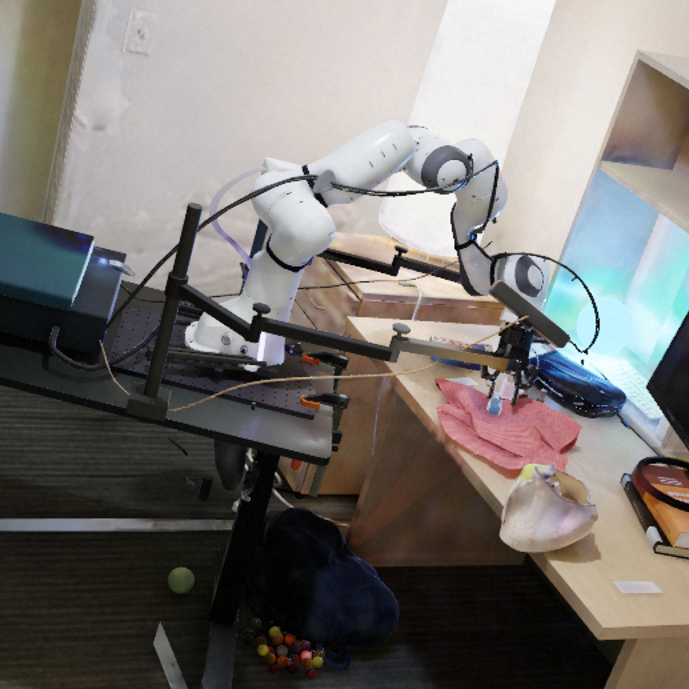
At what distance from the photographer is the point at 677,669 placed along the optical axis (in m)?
2.877

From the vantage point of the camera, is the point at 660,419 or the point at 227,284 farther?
the point at 227,284

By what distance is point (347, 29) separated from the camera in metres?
4.255

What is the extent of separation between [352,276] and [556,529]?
1.357 m

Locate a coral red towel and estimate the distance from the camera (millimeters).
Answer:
(467, 412), 3270 millimeters

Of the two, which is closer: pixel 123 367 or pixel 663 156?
pixel 123 367

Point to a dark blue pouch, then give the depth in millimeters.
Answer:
(584, 399), 3519 millimeters

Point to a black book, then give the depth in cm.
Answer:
(628,487), 319.9 cm

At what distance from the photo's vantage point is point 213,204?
3255 mm

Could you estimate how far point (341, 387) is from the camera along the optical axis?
4087 millimetres

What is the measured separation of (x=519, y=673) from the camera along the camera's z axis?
149.78 inches

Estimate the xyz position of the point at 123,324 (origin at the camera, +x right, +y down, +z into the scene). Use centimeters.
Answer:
(-48.9, -4.4, 322.1)

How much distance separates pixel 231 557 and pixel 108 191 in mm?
1304

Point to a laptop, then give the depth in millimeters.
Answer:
(3, 268), 2999 millimeters

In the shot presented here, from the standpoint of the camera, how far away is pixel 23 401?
4.346 m

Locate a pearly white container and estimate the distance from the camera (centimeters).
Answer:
(536, 501), 286.8 centimeters

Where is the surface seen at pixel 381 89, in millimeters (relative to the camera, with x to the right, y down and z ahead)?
(109, -754, 4397)

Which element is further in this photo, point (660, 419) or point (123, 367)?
point (660, 419)

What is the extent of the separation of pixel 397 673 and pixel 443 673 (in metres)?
0.128

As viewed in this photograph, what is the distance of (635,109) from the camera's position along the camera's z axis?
3677 mm

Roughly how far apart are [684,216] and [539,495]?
0.930 metres

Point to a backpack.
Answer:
[363, 611]

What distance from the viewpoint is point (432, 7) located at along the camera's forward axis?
4329 mm
